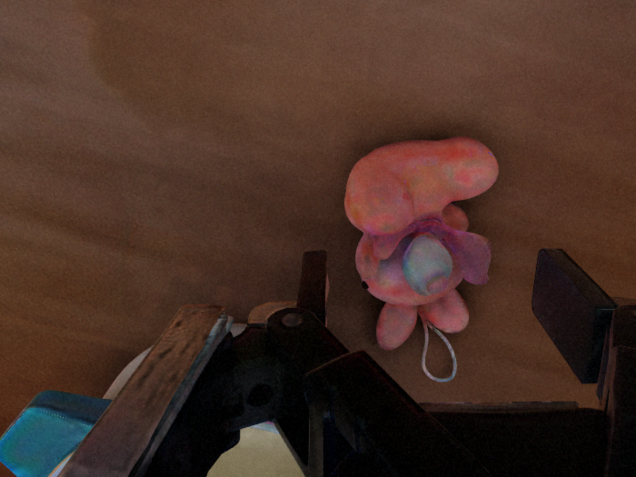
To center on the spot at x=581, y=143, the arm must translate right.
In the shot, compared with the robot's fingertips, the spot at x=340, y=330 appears lower.
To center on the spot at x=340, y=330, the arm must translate left.
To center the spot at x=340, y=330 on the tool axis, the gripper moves 28 mm left and 47 mm down.
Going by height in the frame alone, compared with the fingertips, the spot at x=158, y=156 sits higher.
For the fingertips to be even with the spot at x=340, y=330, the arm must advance 36 mm.
